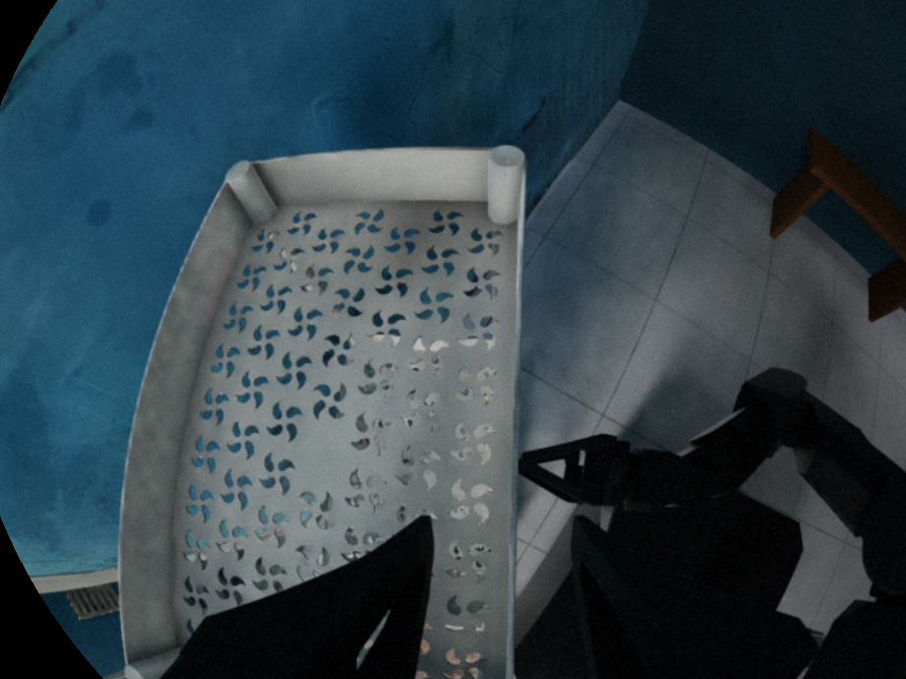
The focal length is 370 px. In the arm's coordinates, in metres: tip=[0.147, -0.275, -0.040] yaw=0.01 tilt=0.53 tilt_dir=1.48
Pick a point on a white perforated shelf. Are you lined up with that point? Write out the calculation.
White perforated shelf: at (213, 253)
Spot straight below the gripper: (494, 508)
Error right in the picture ≈ -0.173 m
Error up in the picture ≈ 0.123 m
Picture right, in the arm's axes = (cos(yaw), sin(yaw)) = (cos(0.01), sin(0.01)) = (1.000, 0.010)
Picture up, in the arm's axes = (-sin(yaw), cos(yaw)) = (-0.010, 1.000)
Move = error right * picture right + error up * picture up = -0.173 * (1.000, 0.010) + 0.123 * (-0.010, 1.000) = (-0.174, 0.121) m
Goal = tip + move = (0.147, -0.275) + (-0.174, 0.121) = (-0.027, -0.154) m
Distance to move = sqrt((-0.174)^2 + 0.121^2) = 0.212 m
Lined up (within 0.02 m)? 0.212 >= 0.02, so no
